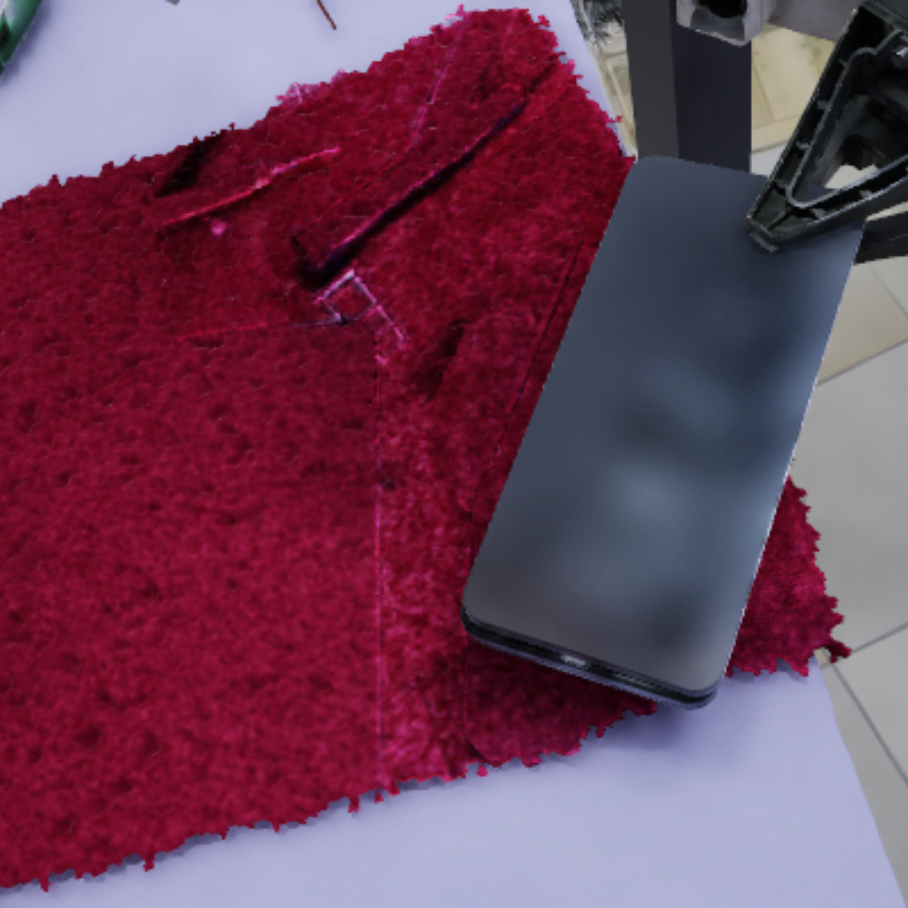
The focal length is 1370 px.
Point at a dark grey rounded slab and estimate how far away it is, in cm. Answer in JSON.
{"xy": [716, 387], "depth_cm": 38.3}
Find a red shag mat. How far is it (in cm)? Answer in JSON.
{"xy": [198, 500], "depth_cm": 44.2}
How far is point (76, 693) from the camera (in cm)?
42.0
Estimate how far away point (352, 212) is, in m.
0.488
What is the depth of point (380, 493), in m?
0.430
